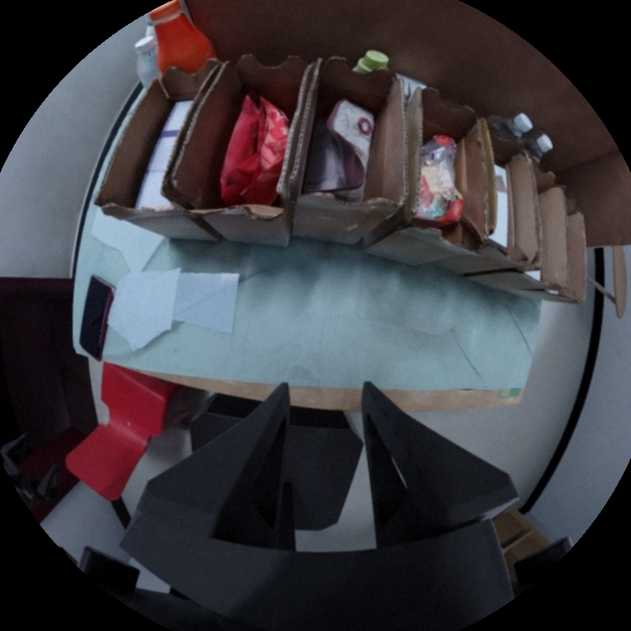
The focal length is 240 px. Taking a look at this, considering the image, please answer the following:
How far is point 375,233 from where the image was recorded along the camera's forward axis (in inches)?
13.08

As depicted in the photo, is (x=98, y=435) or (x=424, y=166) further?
(x=98, y=435)

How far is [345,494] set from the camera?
75.9 centimetres

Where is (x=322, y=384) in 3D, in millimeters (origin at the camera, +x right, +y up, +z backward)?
(12, -124, -413)

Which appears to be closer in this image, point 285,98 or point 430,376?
point 285,98

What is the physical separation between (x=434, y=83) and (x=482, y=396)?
0.673m

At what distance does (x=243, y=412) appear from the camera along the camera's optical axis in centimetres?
73.2

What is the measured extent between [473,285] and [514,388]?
346mm

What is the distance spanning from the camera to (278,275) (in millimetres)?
387

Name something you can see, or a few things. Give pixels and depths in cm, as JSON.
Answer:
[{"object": "red seat", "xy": [126, 436], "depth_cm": 59.1}, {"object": "red snack packet", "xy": [249, 132], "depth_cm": 25.1}, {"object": "brown cardboard box", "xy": [326, 213], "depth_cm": 26.0}, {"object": "thin flat sheets", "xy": [153, 309], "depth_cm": 33.7}]

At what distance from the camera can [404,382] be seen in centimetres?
43.1

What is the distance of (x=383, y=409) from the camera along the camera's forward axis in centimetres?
7.2

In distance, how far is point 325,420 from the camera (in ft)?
2.539

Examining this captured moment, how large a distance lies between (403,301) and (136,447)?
0.954m

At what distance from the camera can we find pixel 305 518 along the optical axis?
755 millimetres

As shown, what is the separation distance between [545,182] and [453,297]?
32.7 cm

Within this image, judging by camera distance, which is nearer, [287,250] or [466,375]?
[287,250]

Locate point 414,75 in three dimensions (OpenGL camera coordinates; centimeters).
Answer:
(16.4, 39.8, -22.7)
